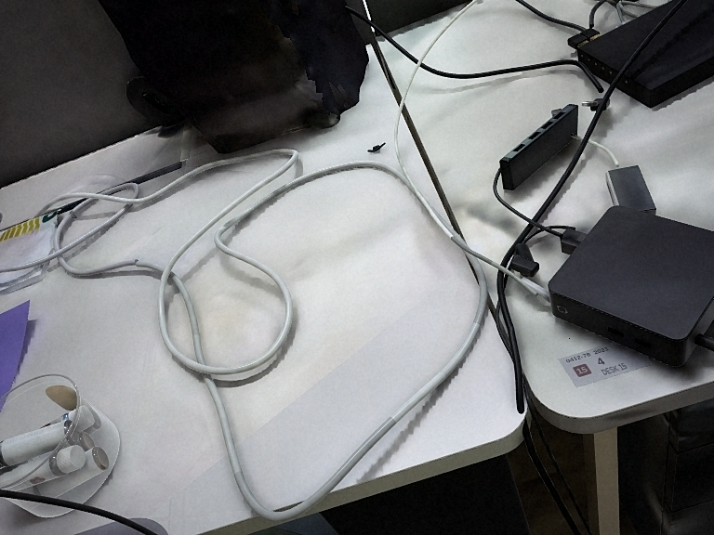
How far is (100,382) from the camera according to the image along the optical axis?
65.5cm

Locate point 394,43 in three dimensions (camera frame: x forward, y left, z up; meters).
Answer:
(0.848, -0.053, 0.314)

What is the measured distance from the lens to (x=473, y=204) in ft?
2.18

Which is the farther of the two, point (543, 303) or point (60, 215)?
point (60, 215)

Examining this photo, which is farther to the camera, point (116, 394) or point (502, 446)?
point (116, 394)

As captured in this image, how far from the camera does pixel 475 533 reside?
2.207 ft

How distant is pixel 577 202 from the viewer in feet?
2.02

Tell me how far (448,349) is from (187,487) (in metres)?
0.26

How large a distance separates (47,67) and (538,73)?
2.489 ft

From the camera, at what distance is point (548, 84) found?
77.4 centimetres

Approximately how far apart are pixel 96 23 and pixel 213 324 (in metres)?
0.58

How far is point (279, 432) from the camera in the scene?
1.765 ft

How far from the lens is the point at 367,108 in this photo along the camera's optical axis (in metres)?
0.88

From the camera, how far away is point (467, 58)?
34.75 inches

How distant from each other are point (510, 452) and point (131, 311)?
82.0 centimetres

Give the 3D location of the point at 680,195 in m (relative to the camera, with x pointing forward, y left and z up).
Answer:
(0.581, -0.309, 0.069)
